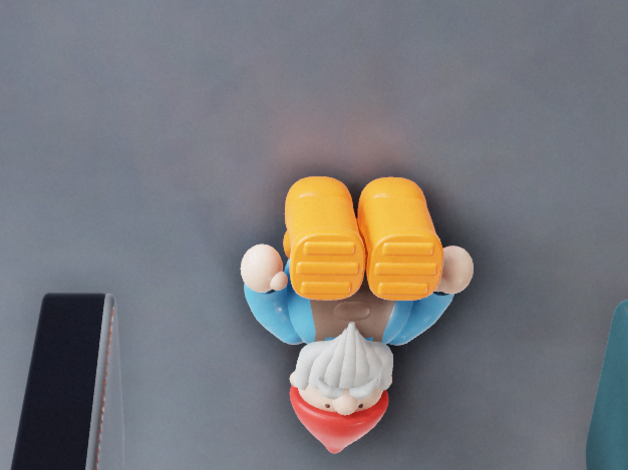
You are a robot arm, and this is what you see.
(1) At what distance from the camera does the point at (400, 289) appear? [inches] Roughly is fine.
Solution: The camera is 5 inches from the point at (400, 289).
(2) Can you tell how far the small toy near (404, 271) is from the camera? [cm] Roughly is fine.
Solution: Maybe 14 centimeters.
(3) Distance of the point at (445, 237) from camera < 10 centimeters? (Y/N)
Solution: N.
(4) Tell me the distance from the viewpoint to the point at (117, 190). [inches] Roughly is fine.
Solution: Roughly 6 inches.
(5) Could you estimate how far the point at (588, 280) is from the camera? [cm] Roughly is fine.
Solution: It's roughly 16 centimeters from the lens.
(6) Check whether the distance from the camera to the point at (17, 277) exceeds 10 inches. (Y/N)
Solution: N.
